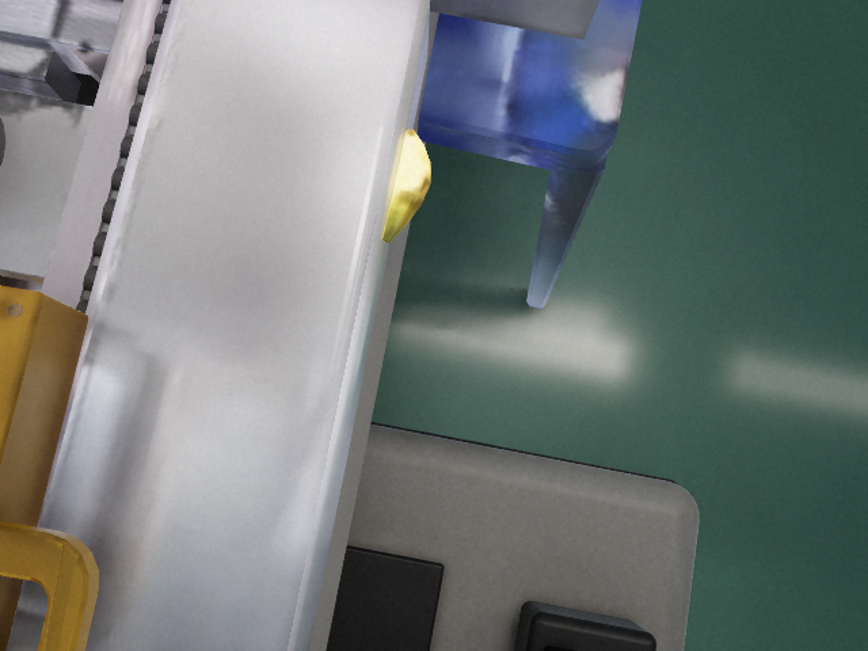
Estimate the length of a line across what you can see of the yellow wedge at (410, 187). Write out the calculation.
Actual size ~ 1.5 cm
Edges: (394, 184), (427, 192)
Size in pixels = sqrt((427 - 394)**2 + (192 - 184)**2) = 34 px
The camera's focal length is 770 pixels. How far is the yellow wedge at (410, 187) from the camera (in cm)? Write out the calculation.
Distance from the camera = focal length * actual size / size in pixels = 770 * 1.5 / 34 = 34.0 cm
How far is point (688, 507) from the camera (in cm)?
88.8
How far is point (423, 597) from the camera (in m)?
0.85
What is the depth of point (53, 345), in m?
0.30
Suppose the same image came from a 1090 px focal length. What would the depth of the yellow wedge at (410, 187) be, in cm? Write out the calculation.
Distance from the camera = focal length * actual size / size in pixels = 1090 * 1.5 / 34 = 48.1 cm
